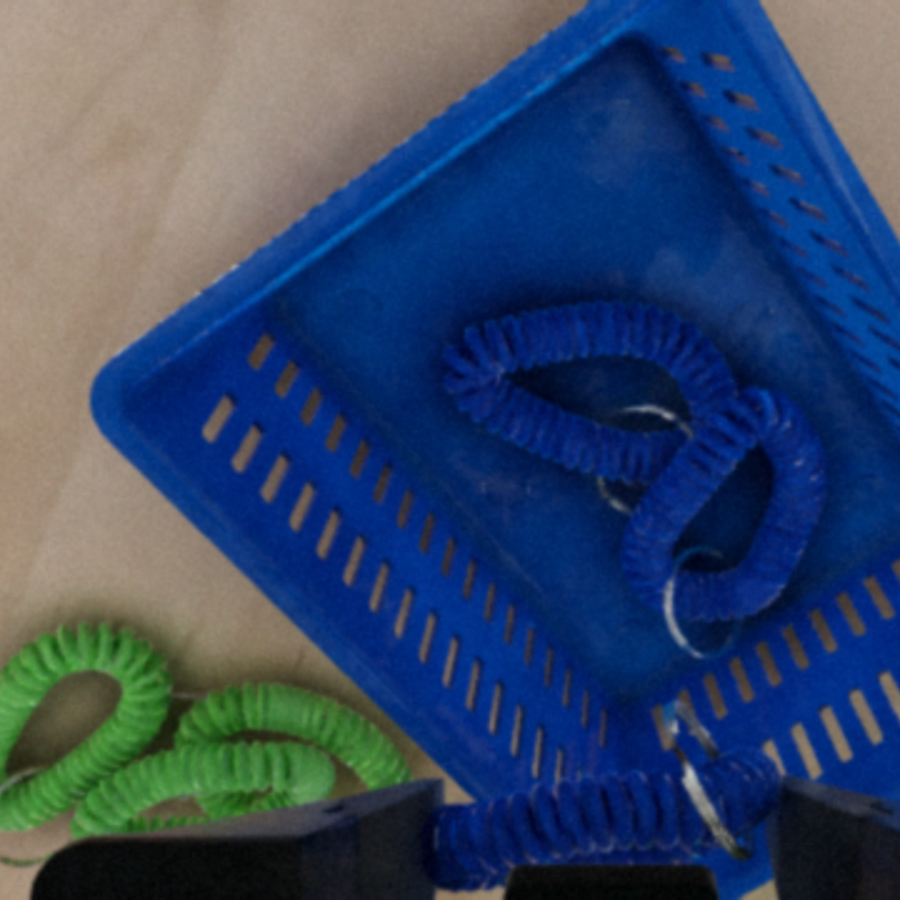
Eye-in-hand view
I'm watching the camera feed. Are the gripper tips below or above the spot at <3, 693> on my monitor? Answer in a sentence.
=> In the photo, the gripper tips are below the spot at <3, 693>.
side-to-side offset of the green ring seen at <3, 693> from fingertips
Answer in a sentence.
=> The lateral move that lines the hand up with the green ring seen at <3, 693> is 129 mm to the left.
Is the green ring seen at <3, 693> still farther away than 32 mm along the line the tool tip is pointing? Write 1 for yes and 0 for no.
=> 1
